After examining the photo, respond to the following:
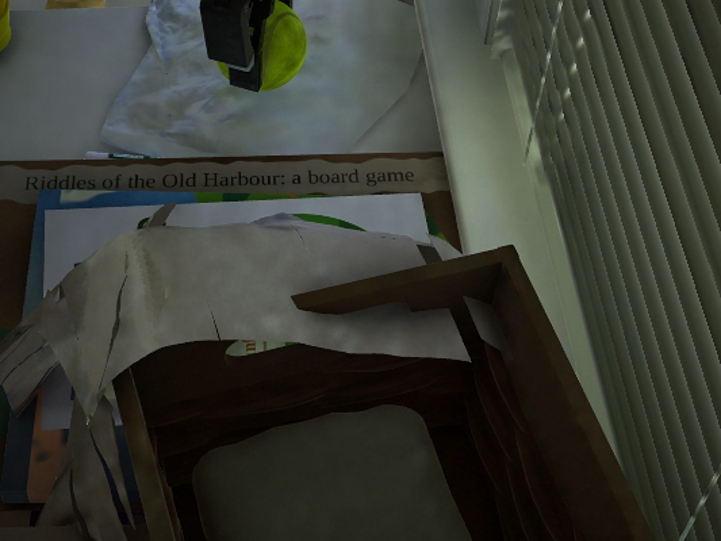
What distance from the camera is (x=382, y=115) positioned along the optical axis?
0.951 meters

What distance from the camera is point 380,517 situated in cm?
55.0

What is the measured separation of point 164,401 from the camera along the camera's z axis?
569mm

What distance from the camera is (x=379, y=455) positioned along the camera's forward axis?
22.38 inches

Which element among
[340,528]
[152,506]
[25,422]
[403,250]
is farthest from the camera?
[25,422]

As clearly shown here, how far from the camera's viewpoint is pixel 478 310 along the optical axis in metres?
0.580

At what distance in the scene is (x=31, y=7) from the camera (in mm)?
1310

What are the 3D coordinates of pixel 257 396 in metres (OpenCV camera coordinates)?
(-0.045, 0.056, 0.586)

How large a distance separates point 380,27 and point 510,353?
475 millimetres

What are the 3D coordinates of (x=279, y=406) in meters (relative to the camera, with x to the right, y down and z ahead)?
(-0.036, 0.061, 0.594)

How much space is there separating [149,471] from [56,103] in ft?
1.631

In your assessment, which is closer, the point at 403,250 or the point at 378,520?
the point at 378,520

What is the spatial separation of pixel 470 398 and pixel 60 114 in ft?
1.423

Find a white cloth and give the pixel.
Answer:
(108, 318)

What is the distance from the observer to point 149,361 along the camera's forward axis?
21.50 inches

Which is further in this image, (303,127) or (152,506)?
(303,127)

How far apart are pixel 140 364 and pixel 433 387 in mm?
150

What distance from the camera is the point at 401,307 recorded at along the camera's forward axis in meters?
0.579
